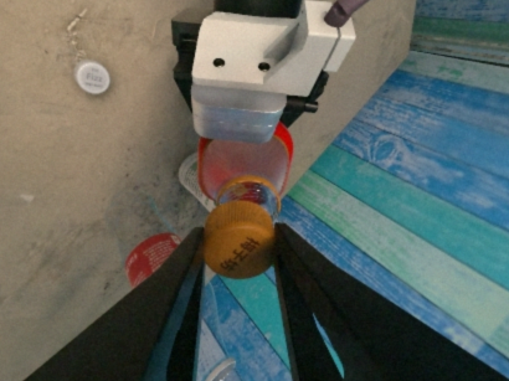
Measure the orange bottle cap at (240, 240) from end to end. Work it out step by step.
Real span ≈ 3.2 cm
Endpoints: (240, 199), (240, 278)
Span in pixels = 278 - 199 = 79 px
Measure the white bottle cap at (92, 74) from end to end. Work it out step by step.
Real span ≈ 3.0 cm
Endpoints: (80, 87), (102, 65)
Span in pixels = sqrt((102 - 80)^2 + (87 - 65)^2) = 31 px
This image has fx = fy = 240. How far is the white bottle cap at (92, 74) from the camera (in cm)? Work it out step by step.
Depth = focal length * real span / span in pixels = 240 * 3.0 / 31 = 23.2 cm
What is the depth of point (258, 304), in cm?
56.2
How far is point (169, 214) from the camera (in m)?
0.410
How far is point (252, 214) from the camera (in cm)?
9.2
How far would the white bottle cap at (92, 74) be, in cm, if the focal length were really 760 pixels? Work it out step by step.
Depth = focal length * real span / span in pixels = 760 * 3.0 / 31 = 73.5 cm
